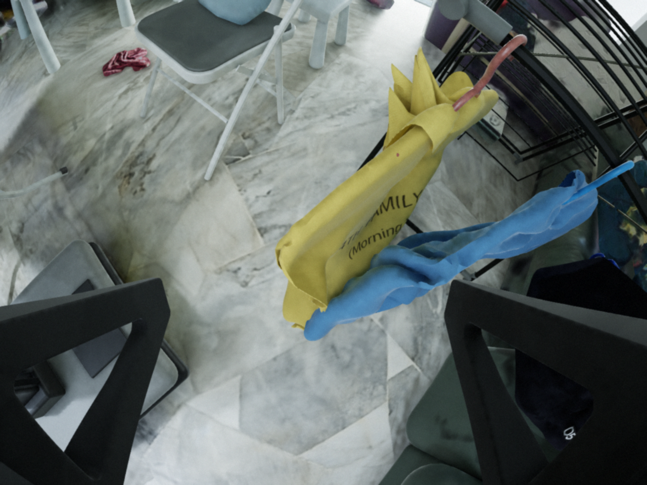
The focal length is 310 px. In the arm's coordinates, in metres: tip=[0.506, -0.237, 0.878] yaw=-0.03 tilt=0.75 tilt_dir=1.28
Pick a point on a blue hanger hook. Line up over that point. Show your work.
Blue hanger hook: pixel (622, 166)
Going straight down, the gripper lands at: (252, 334)
Error right in the picture ≈ 0.296 m
Error up in the picture ≈ 0.114 m
Picture right, in the arm's axes = (cos(yaw), sin(yaw)) = (cos(-0.03), sin(-0.03)) = (1.000, -0.030)
Picture up, in the arm's axes = (-sin(yaw), cos(yaw)) = (0.030, 1.000)
Move = error right × picture right + error up × picture up = 0.296 × (1.000, -0.030) + 0.114 × (0.030, 1.000) = (0.299, 0.105) m
Goal = tip + move = (0.506, -0.237) + (0.299, 0.105) = (0.805, -0.132) m
Length of the move = √(0.299² + 0.105²) = 0.317 m
Lined up already (within 0.02 m)? 0.317 ≥ 0.02, so no
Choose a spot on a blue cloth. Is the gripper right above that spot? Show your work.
Blue cloth: pixel (427, 260)
Going straight down, the gripper lands at: (252, 334)
Error right in the picture ≈ 0.153 m
Error up in the picture ≈ 0.062 m
Picture right, in the arm's axes = (cos(yaw), sin(yaw)) = (cos(-0.03), sin(-0.03)) = (1.000, -0.030)
Picture up, in the arm's axes = (-sin(yaw), cos(yaw)) = (0.030, 1.000)
Move = error right × picture right + error up × picture up = 0.153 × (1.000, -0.030) + 0.062 × (0.030, 1.000) = (0.155, 0.057) m
Goal = tip + move = (0.506, -0.237) + (0.155, 0.057) = (0.661, -0.180) m
Length of the move = √(0.155² + 0.057²) = 0.165 m
Lined up (within 0.02 m)? 0.165 ≥ 0.02, so no
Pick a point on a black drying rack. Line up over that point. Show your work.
Black drying rack: pixel (610, 151)
Going straight down, the gripper lands at: (252, 334)
Error right in the picture ≈ 0.287 m
Error up in the picture ≈ 0.131 m
Picture right, in the arm's axes = (cos(yaw), sin(yaw)) = (cos(-0.03), sin(-0.03)) = (1.000, -0.030)
Picture up, in the arm's axes = (-sin(yaw), cos(yaw)) = (0.030, 1.000)
Move = error right × picture right + error up × picture up = 0.287 × (1.000, -0.030) + 0.131 × (0.030, 1.000) = (0.291, 0.122) m
Goal = tip + move = (0.506, -0.237) + (0.291, 0.122) = (0.797, -0.115) m
Length of the move = √(0.291² + 0.122²) = 0.316 m
Lined up already (within 0.02 m)? 0.316 ≥ 0.02, so no
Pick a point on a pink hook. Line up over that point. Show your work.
Pink hook: pixel (499, 59)
Going straight down, the gripper lands at: (252, 334)
Error right in the picture ≈ 0.164 m
Error up in the picture ≈ 0.198 m
Picture right, in the arm's axes = (cos(yaw), sin(yaw)) = (cos(-0.03), sin(-0.03)) = (1.000, -0.030)
Picture up, in the arm's axes = (-sin(yaw), cos(yaw)) = (0.030, 1.000)
Move = error right × picture right + error up × picture up = 0.164 × (1.000, -0.030) + 0.198 × (0.030, 1.000) = (0.170, 0.193) m
Goal = tip + move = (0.506, -0.237) + (0.170, 0.193) = (0.676, -0.044) m
Length of the move = √(0.170² + 0.193²) = 0.257 m
Lined up already (within 0.02 m)? 0.257 ≥ 0.02, so no
